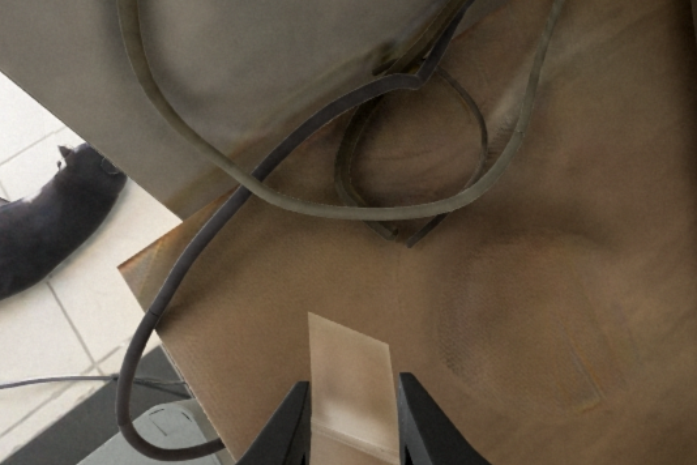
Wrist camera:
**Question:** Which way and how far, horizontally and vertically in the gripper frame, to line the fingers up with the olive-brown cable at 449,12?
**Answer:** 3.6 cm right, 8.7 cm up

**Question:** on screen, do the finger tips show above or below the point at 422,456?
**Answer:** above

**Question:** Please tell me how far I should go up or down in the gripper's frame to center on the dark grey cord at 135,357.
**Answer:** 1.6 cm down

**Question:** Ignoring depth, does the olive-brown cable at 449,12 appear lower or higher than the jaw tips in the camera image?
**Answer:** higher

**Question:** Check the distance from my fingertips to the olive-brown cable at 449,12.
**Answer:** approx. 13.6 cm

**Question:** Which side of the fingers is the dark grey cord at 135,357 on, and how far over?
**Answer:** 6.9 cm left

